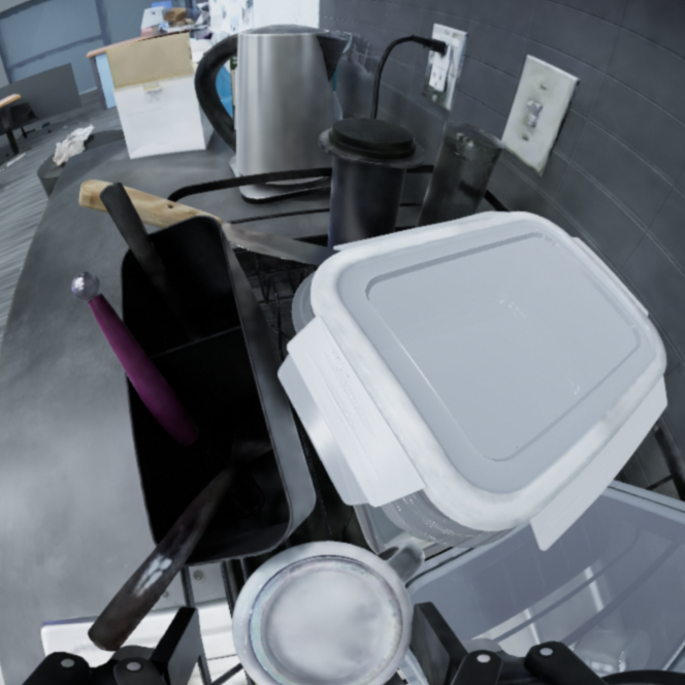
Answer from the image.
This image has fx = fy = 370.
Prompt: Check whether the distance from the camera to the cup at (354, 640) is below 76 mm.
Response: No

Prompt: what is distance of the spot at pixel (353, 357) to the camera
(Unit: mm)
Response: ~126 mm

Prompt: the depth at the dark utensil at (177, 550)? (Unit: mm)
Response: ~104 mm

Prompt: Farther one, the spot at pixel (511, 519) or the silver electric kettle at (276, 91)?
Response: The silver electric kettle at (276, 91)

Prompt: What is the distance between the camera and the spot at pixel (263, 430)? (Unit: mm)
Response: ~200 mm

Prompt: Depth estimate for the spot at pixel (664, 492), please. (Unit: mm)
Response: ~234 mm

